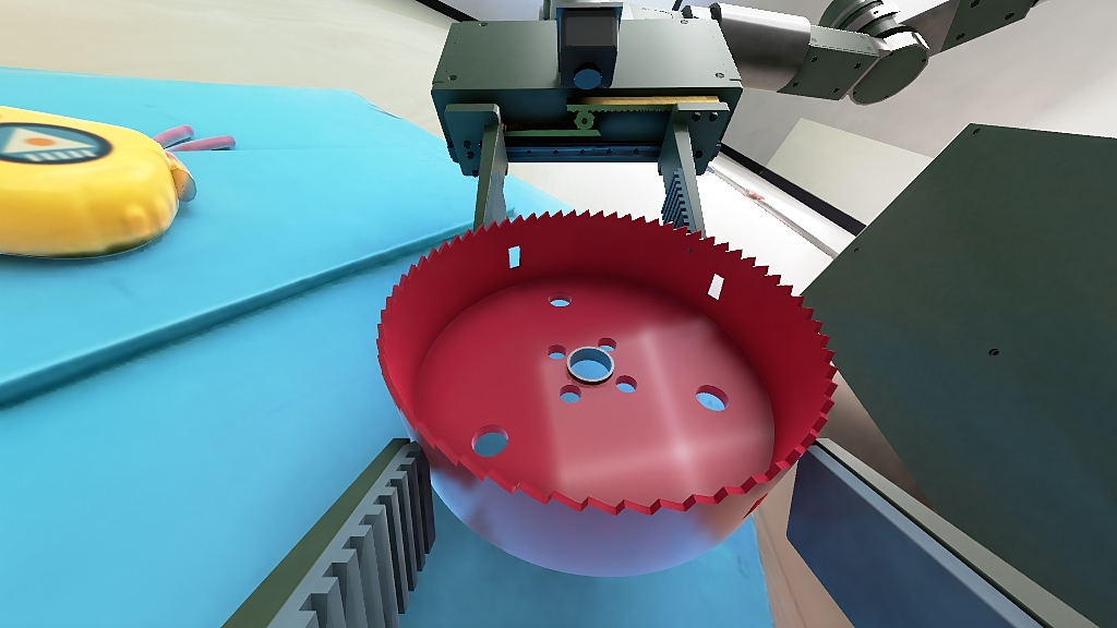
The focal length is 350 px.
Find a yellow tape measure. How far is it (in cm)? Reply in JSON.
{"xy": [103, 207], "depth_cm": 13.5}
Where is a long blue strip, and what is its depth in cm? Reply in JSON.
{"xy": [278, 250], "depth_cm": 18.5}
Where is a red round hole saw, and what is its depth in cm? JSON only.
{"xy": [497, 328], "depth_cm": 13.3}
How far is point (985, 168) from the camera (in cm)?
25.1
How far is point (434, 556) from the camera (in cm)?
11.9
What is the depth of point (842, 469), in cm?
6.4
